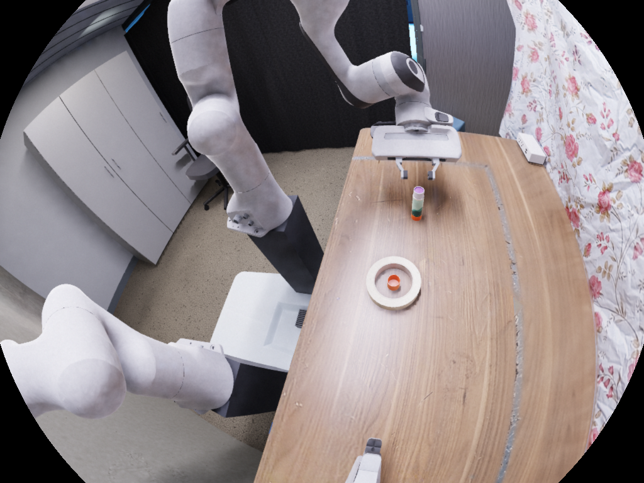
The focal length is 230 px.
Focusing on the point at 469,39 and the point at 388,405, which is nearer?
the point at 388,405

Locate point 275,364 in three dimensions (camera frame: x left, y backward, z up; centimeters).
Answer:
(19.8, -88.9, -52.6)

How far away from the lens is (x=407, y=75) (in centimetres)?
34.4

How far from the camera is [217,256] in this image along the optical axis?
183.6 cm

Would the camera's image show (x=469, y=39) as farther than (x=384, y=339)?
Yes

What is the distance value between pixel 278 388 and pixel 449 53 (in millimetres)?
2250

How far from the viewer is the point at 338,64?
38.6cm

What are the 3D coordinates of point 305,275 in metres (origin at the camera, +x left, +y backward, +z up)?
(0.060, -0.863, -0.126)

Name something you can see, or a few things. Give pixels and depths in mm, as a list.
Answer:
- glue stick (417, 213): 525 mm
- white box (533, 149): 531 mm
- tape roll (386, 304): 430 mm

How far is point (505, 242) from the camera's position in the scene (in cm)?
44.7

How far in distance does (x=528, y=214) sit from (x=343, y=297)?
56.3 centimetres

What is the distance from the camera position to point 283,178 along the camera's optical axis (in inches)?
86.81

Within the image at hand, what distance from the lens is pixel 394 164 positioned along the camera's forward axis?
2.248ft

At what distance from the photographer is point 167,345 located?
0.331 metres

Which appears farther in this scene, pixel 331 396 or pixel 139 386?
pixel 331 396

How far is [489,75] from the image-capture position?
1.164 m

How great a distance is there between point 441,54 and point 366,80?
1.589m

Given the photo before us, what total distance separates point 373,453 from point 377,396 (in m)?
0.225
